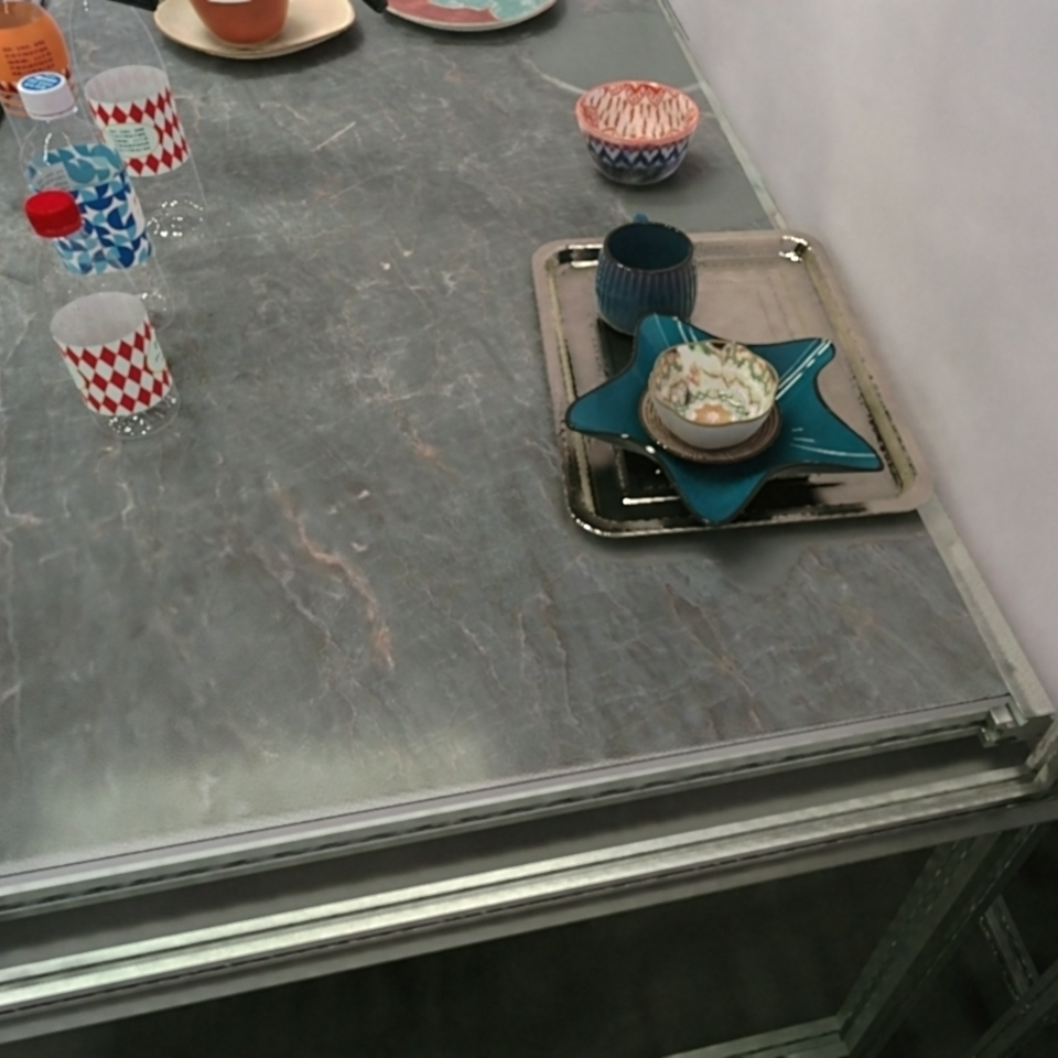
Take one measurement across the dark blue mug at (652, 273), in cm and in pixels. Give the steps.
Actual size: about 8.0 cm
Edges: (595, 273), (697, 273)
Apparent size = 697 - 595 = 102 px
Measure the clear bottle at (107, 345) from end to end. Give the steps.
Actual size: about 15.4 cm
Edges: (61, 229), (144, 436)
Apparent size = sqrt((144 - 61)^2 + (436 - 229)^2) = 223 px
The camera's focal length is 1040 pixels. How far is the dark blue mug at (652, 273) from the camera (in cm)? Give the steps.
Depth = focal length * actual size / apparent size = 1040 * 8.0 / 102 = 81.6 cm
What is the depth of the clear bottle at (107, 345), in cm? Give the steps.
Depth = focal length * actual size / apparent size = 1040 * 15.4 / 223 = 71.8 cm
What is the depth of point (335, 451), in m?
0.741
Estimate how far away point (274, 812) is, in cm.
55.8
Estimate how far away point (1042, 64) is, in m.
0.584
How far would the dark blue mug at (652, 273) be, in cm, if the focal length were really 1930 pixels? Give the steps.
Depth = focal length * actual size / apparent size = 1930 * 8.0 / 102 = 151.4 cm
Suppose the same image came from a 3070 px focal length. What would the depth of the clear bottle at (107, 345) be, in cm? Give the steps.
Depth = focal length * actual size / apparent size = 3070 * 15.4 / 223 = 212.0 cm
